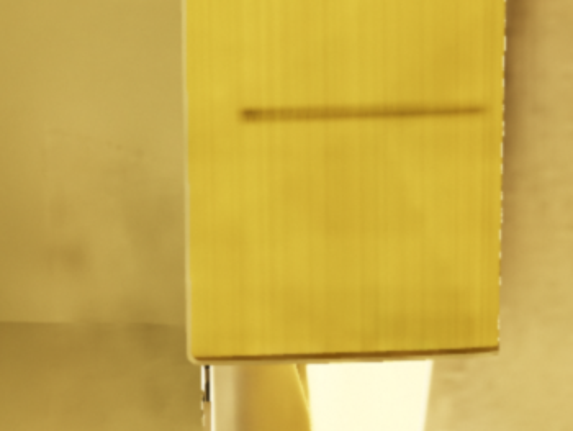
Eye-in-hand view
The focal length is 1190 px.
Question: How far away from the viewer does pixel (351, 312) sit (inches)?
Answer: 4.1 inches

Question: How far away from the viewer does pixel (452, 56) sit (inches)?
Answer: 4.1 inches

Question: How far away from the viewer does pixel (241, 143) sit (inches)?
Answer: 4.1 inches

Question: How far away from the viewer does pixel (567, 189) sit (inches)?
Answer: 5.0 inches

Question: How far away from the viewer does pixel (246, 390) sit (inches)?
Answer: 12.3 inches

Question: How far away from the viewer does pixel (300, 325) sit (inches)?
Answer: 4.1 inches

